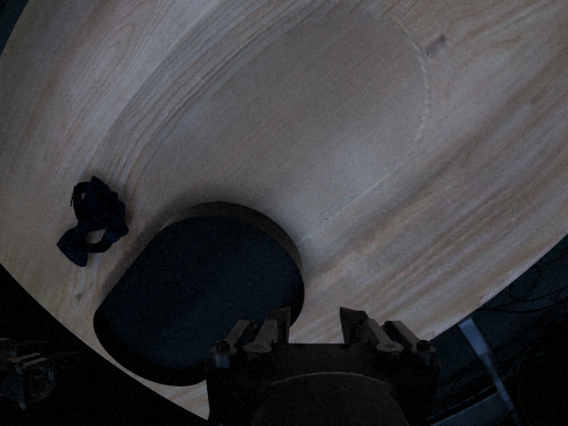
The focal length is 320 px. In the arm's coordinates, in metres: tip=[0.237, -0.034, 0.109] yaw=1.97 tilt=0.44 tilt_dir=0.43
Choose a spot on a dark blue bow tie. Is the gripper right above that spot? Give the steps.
Dark blue bow tie: at (101, 205)
Spot straight below the gripper: (312, 252)
Error right in the image ~ -0.202 m
Error up in the image ~ 0.052 m
Image right, in the arm's axes = (cos(yaw), sin(yaw)) = (cos(1.97), sin(1.97)) = (-0.389, 0.921)
Image up, in the arm's axes = (-sin(yaw), cos(yaw)) = (-0.921, -0.389)
Move = error right * image right + error up * image up = -0.202 * (-0.389, 0.921) + 0.052 * (-0.921, -0.389) = (0.031, -0.206) m
Target = tip + move = (0.237, -0.034) + (0.031, -0.206) = (0.268, -0.240) m
Distance to move = sqrt(0.031**2 + (-0.206)**2) = 0.208 m
Lined up (within 0.02 m)? 0.208 >= 0.02, so no
